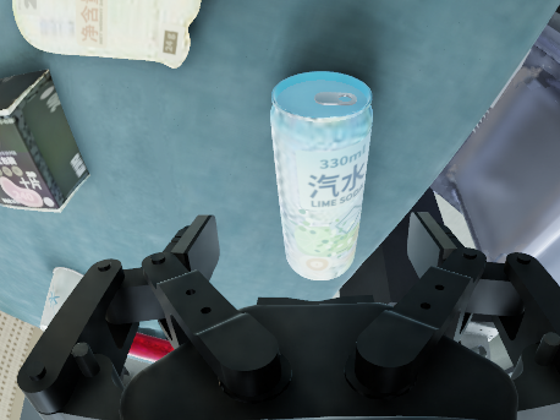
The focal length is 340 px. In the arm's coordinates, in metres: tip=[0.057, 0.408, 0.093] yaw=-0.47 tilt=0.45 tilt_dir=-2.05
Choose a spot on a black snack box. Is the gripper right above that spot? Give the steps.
Black snack box: at (14, 167)
Spot straight below the gripper: (312, 178)
Gap right in the picture ≈ -0.212 m
Gap up in the picture ≈ 0.007 m
Picture right, in the arm's axes = (cos(yaw), sin(yaw)) = (cos(-0.47), sin(-0.47)) = (0.892, -0.453)
Picture up, in the arm's axes = (-sin(yaw), cos(yaw)) = (0.453, 0.892)
Move = gap right × picture right + gap up × picture up = -0.212 × (0.892, -0.453) + 0.007 × (0.453, 0.892) = (-0.186, 0.102) m
New position = tip + move = (0.057, 0.408) + (-0.186, 0.102) = (-0.129, 0.510) m
Distance to move = √((-0.186)² + 0.102²) = 0.212 m
Lined up (within 0.02 m)? 0.212 ≥ 0.02, so no
